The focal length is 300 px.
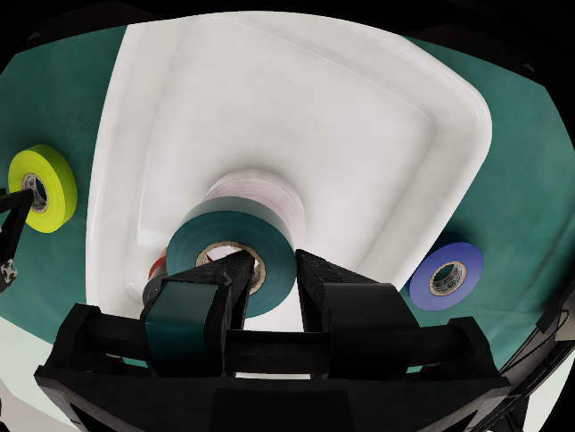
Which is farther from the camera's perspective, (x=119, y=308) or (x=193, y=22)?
(x=119, y=308)

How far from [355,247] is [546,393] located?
3.719ft

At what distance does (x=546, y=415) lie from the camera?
0.779 metres

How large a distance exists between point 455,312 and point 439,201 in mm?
170

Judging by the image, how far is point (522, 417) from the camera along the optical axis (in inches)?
13.47

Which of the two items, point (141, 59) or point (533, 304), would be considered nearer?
point (141, 59)

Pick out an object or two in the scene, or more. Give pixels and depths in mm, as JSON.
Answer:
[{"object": "green tape", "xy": [234, 218], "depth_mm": 137}, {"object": "yellow tape", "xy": [61, 181], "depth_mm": 186}]

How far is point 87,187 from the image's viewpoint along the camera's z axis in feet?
0.677

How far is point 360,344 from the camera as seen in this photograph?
76 mm

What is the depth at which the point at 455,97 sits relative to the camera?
14.5 cm

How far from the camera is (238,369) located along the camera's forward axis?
0.083 metres

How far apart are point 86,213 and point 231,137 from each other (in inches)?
5.88

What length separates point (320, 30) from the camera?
14.1 cm

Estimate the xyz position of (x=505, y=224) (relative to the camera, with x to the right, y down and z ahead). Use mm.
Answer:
(203, 7, 224)

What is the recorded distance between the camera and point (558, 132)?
18.3cm

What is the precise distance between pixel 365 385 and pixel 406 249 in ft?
0.485

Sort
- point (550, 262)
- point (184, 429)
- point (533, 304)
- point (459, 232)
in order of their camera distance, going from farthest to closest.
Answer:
point (533, 304), point (550, 262), point (459, 232), point (184, 429)

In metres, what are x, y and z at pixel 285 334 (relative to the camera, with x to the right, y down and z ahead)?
(-0.001, 0.036, 0.086)
